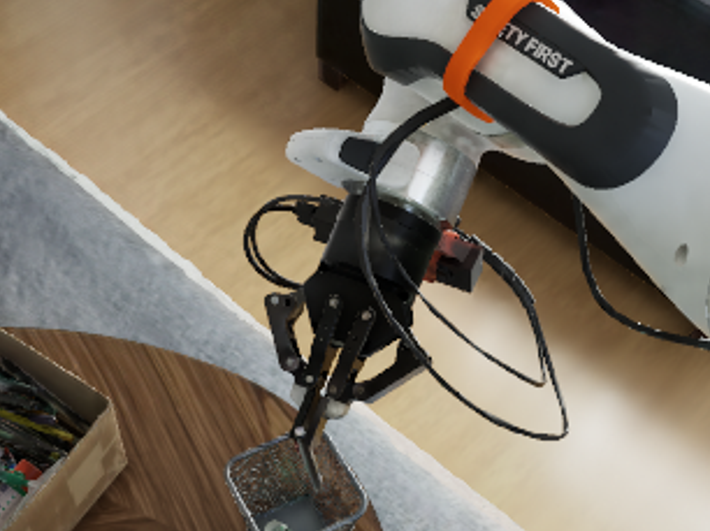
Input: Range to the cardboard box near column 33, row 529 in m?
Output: 0.86
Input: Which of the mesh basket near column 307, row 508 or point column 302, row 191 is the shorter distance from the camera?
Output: mesh basket near column 307, row 508
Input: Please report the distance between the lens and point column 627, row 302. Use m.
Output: 2.33
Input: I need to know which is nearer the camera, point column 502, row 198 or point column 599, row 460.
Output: point column 599, row 460
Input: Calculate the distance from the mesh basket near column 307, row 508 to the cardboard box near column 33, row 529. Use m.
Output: 0.25
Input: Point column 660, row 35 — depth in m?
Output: 2.21
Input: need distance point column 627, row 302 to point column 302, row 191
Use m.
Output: 0.79
